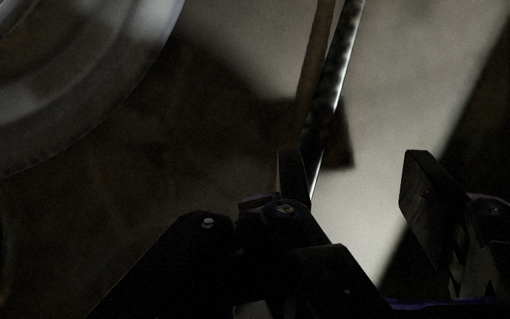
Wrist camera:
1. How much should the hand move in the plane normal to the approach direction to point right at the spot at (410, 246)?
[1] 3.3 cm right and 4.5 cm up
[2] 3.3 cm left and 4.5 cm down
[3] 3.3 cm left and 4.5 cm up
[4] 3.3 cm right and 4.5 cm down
4
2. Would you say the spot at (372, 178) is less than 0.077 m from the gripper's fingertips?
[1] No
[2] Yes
2
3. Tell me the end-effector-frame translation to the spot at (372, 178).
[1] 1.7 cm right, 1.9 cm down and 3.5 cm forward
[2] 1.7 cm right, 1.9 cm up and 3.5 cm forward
1
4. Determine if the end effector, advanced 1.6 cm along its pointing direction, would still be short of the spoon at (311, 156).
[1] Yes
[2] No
1
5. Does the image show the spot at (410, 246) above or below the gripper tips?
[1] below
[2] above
1
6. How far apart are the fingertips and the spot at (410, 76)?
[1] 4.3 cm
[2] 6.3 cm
2
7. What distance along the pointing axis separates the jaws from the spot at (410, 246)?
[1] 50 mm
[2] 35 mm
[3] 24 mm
3
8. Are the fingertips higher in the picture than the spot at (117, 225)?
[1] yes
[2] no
1
